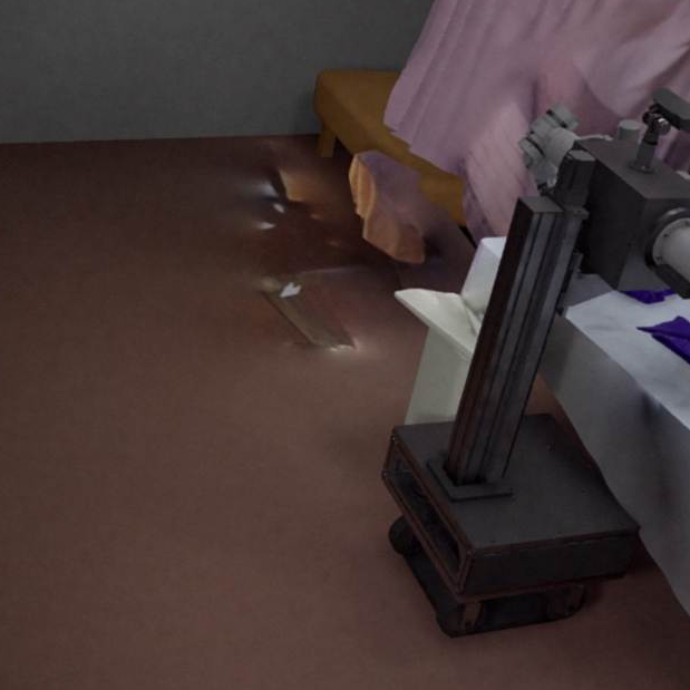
distance from camera to the spot at pixel (x=145, y=513): 3.5 m
farther of the spot at pixel (x=297, y=571) and the spot at pixel (x=681, y=120): the spot at pixel (x=297, y=571)
the folded purple napkin at (x=680, y=337) depth estimate: 3.4 m
distance camera to the spot at pixel (x=462, y=340): 3.6 m
the spot at pixel (x=350, y=546) camera range: 3.6 m
distance from the spot at pixel (x=142, y=581) to the folded purple napkin at (x=680, y=337): 1.6 m
the spot at pixel (x=470, y=610) depth: 3.2 m
the spot at pixel (x=681, y=120) distance from the spot at pixel (x=462, y=340): 1.0 m
